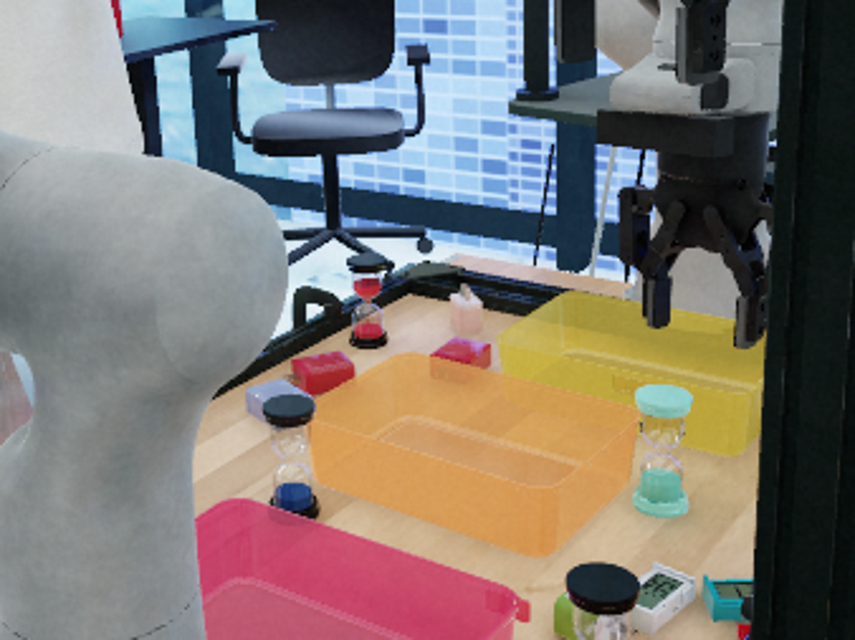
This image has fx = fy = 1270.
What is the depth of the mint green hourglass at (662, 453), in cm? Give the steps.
True size: about 11.1 cm
Edge pixels: (661, 518), (664, 384)
Size in pixels = sqrt((664 - 661)^2 + (518 - 384)^2) = 134 px
Distance = focal length * true size / size in pixels = 1270 * 11.1 / 134 = 105.2 cm
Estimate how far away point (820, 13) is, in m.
0.413
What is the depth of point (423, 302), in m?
1.596
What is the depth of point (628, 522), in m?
1.060
